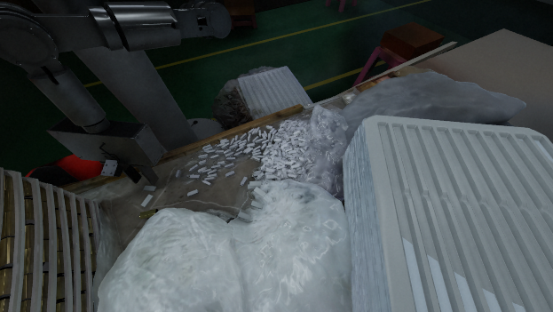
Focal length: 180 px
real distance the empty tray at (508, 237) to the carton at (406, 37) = 1333 mm
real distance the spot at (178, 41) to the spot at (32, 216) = 406 mm
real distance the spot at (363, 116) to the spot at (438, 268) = 370 mm
